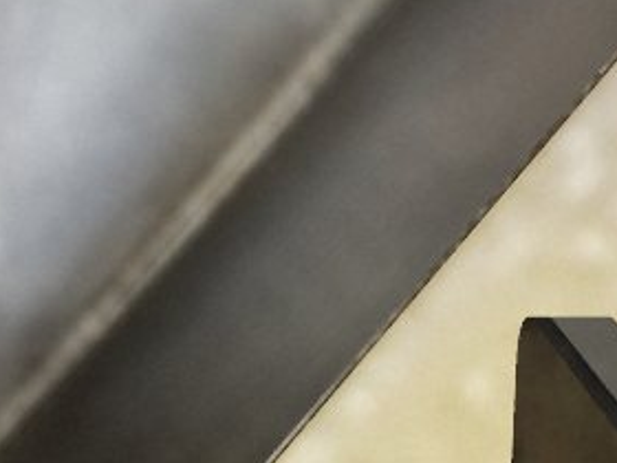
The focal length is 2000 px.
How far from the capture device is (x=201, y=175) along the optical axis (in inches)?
22.45

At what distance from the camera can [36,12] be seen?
22.14 inches

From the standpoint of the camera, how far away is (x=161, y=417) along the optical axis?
1.428 ft

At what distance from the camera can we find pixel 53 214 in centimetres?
56.5

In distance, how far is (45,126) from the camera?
22.20 inches

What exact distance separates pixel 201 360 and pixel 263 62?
150 mm

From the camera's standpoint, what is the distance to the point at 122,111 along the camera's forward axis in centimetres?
56.7

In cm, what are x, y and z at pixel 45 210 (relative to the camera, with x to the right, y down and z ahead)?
(-7.5, -0.6, 56.5)

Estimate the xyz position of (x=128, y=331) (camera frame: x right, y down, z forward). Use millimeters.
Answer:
(-48, 27, 539)

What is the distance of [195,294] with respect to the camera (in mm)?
503

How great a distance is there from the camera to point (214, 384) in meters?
0.418

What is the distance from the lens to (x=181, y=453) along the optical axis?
0.400m

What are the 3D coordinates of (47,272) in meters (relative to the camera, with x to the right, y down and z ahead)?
(-0.074, 0.012, 0.565)
